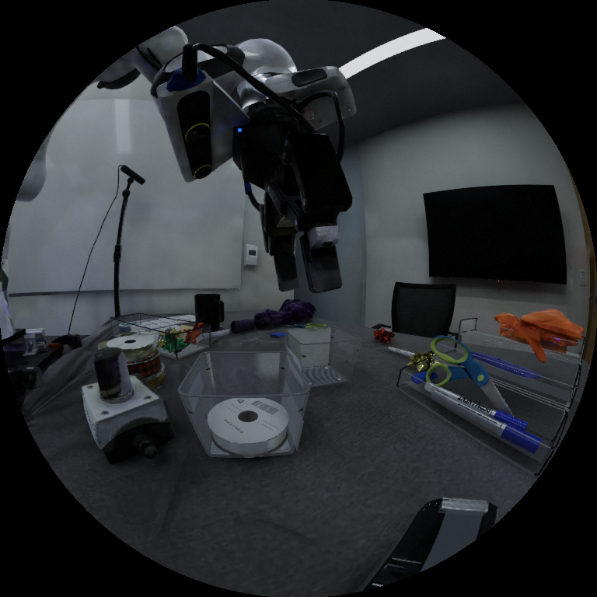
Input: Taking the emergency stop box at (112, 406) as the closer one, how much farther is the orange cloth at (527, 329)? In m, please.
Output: Around 0.057 meters.
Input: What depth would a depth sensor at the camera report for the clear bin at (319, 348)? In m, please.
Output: Around 0.274 meters.
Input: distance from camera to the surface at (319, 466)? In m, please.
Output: Around 0.138 meters.
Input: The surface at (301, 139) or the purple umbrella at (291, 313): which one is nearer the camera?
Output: The surface at (301, 139).
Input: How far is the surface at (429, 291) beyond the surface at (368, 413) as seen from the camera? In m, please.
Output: Around 0.963 meters.
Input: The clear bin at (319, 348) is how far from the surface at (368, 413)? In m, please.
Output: Around 0.108 meters.
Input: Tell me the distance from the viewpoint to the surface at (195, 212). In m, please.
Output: Around 0.961 meters.
